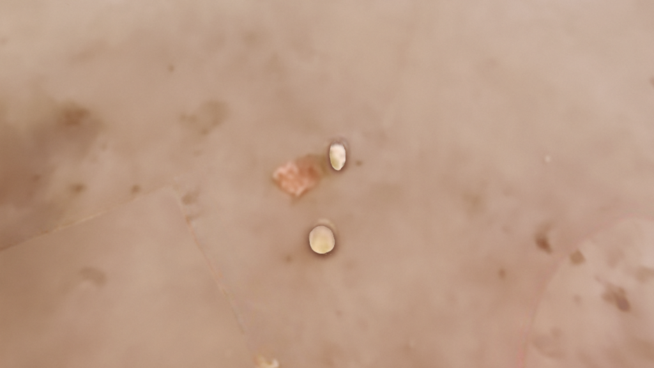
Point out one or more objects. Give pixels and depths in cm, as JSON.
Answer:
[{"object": "pale disc", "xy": [325, 237], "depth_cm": 71.6}]

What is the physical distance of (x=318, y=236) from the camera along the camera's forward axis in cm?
71.7

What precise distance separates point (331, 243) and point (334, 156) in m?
0.135

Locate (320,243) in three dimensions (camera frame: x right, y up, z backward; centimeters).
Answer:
(-0.8, -8.0, -71.2)

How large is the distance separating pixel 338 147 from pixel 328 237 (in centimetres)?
14.4

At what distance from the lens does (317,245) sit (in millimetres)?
711

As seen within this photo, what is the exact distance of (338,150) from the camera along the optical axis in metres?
0.779

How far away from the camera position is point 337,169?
0.774 m

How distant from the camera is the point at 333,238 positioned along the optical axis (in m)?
0.722

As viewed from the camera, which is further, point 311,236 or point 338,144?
point 338,144

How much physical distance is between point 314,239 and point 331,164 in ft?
0.406

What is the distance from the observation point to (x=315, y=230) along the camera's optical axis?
2.379ft

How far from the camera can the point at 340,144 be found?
0.786m

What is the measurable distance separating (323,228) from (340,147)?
0.132 metres

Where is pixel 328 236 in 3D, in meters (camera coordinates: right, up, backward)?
(0.002, -0.072, -0.719)

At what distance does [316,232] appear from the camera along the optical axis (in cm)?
72.1

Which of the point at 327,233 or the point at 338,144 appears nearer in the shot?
the point at 327,233
